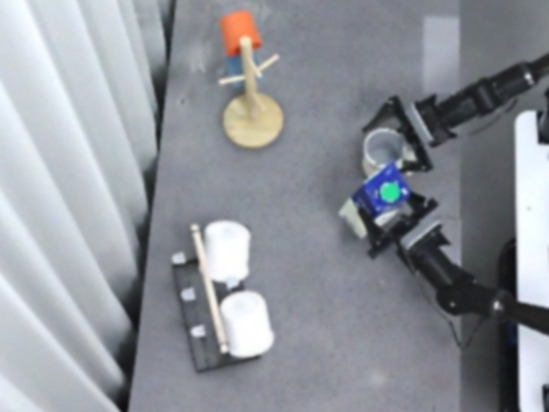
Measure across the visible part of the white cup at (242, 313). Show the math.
True size: about 12.3 cm
Edges: (237, 291), (253, 354)
Apparent size = sqrt((253 - 237)^2 + (354 - 291)^2) = 65 px
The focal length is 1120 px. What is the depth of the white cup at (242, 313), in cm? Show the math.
Depth = focal length * true size / apparent size = 1120 * 12.3 / 65 = 211.9 cm
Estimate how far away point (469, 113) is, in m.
2.12
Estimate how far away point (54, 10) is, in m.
1.60
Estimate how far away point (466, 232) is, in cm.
315.1
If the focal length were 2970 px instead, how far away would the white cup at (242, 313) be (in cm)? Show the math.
Depth = focal length * true size / apparent size = 2970 * 12.3 / 65 = 562.0 cm
